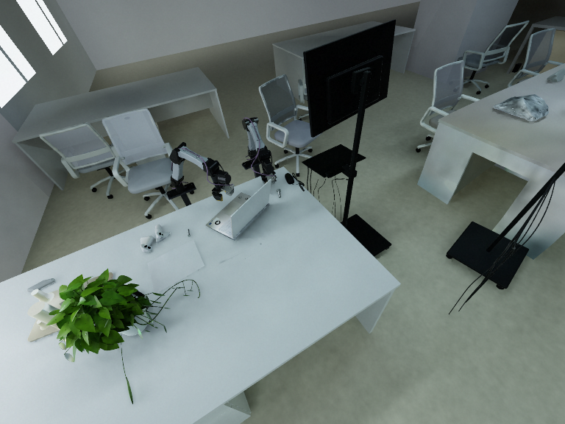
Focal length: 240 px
what depth is the open laptop at pixel (240, 214) at
I need it in meters. 1.37 metres
what depth is the green plant at pixel (118, 302) at
I need it in meters. 0.96 metres
what depth is the point at (205, 167) at
I need it in meters. 1.45 metres
what depth is the white flat rectangular sheet at pixel (171, 264) at
I need it in meters. 1.41 metres
what depth is the point at (90, 408) at
I need it in meters. 0.98 metres
what depth is the chair at pixel (142, 145) at
I need it in meters. 2.60 metres
Give the depth of the point at (370, 293) relative to the camera. I need it in meters. 1.20 metres
